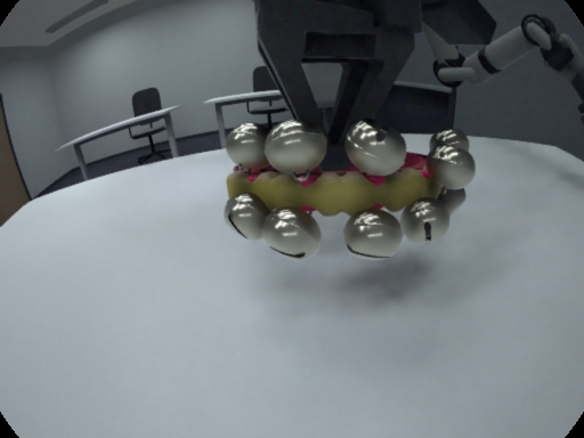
Prompt: Check if the spot at pixel (269, 289) is closer to camera than the handbell @ (261, 186).
Response: nope

Prompt: Which of these two is further from the camera: the spot at pixel (102, 203), the spot at pixel (145, 314)?
Response: the spot at pixel (102, 203)

Prompt: How far off is the spot at pixel (159, 301) from whoever took this picture?
Response: 0.114 meters

